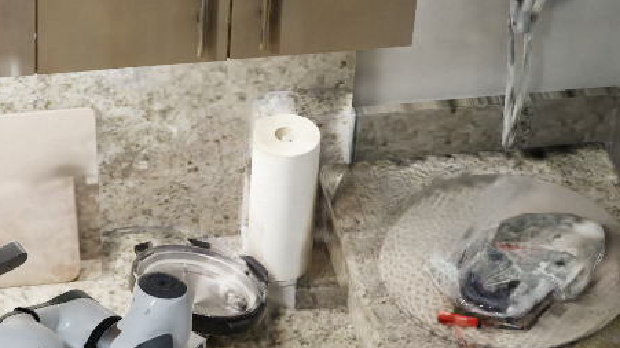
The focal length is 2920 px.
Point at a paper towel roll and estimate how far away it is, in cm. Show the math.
Pixel: (278, 162)
Edge pixels: (279, 280), (288, 114)
Span in pixels = sqrt((288 - 279)^2 + (280 - 114)^2) = 166 px
Actual span ≈ 28.7 cm
Depth = focal length * actual span / span in pixels = 2920 * 28.7 / 166 = 504.8 cm
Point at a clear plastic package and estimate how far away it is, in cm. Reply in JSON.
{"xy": [551, 248], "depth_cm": 470.1}
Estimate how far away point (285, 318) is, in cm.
479.8
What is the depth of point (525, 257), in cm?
468.3
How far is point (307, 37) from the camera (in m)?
4.315
